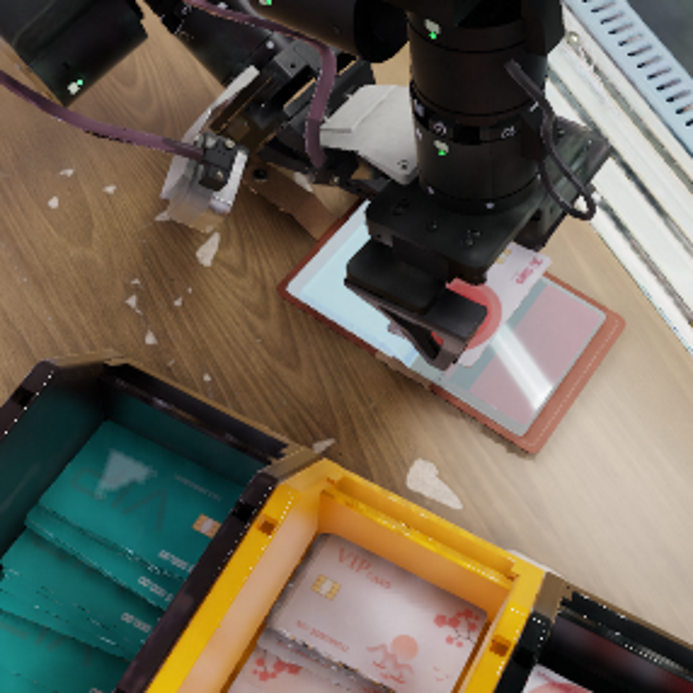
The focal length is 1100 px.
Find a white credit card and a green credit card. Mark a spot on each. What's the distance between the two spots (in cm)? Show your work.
White credit card: at (347, 604), depth ≈ 51.6 cm
Green credit card: at (180, 495), depth ≈ 53.4 cm
Gap across the image ≈ 9.6 cm
Depth gap = 53.4 - 51.6 = 1.8 cm
Total distance = √(gap across the image² + depth gap²) = √(9.6² + 1.8²) = 9.8 cm
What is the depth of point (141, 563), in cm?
51.4
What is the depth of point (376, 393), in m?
0.59
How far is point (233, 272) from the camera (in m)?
0.62
